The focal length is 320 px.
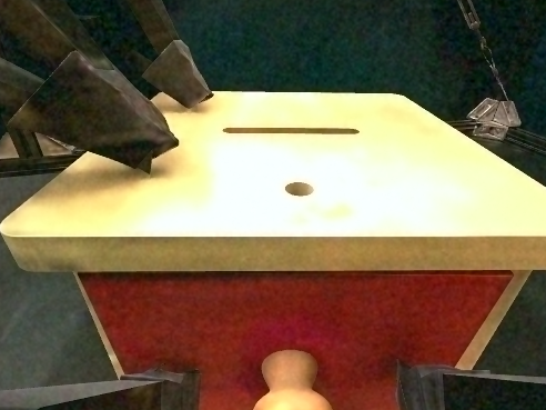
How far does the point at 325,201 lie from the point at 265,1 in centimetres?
32.2

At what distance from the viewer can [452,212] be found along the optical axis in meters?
0.084

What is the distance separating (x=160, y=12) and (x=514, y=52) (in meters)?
0.469

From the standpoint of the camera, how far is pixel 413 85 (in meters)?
0.423

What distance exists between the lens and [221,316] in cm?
9.2

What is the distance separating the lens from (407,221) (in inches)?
3.17

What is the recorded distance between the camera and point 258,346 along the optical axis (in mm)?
101

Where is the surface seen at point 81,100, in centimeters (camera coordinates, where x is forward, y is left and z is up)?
(8.0, 4.9, 2.7)

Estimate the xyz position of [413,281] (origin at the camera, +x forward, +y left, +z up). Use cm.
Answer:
(8.5, -3.7, -2.0)

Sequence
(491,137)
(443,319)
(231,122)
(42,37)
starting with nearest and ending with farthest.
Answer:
(42,37) → (443,319) → (231,122) → (491,137)

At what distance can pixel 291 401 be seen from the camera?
8.7 cm

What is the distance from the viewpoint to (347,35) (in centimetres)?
36.8

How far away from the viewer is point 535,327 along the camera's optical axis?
185 mm

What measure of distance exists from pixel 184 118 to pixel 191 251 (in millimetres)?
94

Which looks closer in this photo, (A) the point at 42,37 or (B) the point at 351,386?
(A) the point at 42,37

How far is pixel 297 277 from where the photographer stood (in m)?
0.083

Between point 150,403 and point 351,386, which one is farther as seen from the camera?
point 351,386

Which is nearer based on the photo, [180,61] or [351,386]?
[351,386]

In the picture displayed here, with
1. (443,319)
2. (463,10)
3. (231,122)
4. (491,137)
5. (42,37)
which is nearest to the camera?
(42,37)

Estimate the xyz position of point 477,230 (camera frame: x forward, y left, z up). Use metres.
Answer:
(0.078, -0.050, -0.006)

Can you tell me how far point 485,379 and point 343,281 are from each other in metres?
0.035

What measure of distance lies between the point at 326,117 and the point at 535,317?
0.175 meters

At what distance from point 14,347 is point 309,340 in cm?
16.6
